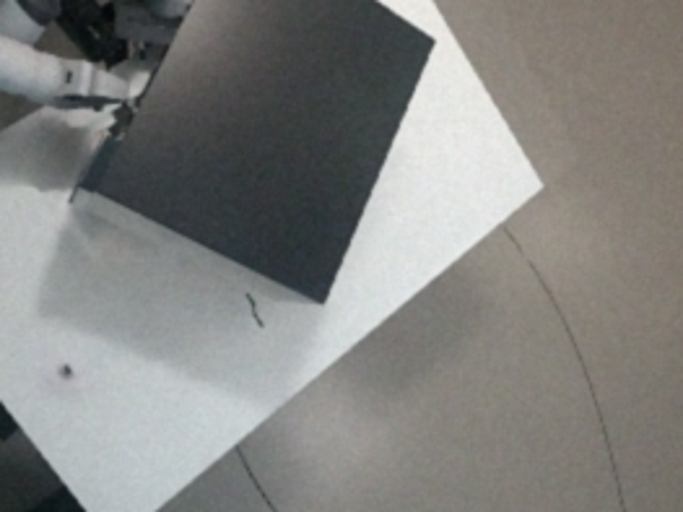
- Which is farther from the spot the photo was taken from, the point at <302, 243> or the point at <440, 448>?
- The point at <440, 448>.
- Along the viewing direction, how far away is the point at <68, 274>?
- About 144 centimeters.
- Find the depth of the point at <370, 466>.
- About 253 centimeters.
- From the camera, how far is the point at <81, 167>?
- About 146 centimeters.
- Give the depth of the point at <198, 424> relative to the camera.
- About 154 centimeters.
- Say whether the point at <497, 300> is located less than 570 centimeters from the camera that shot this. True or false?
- True.
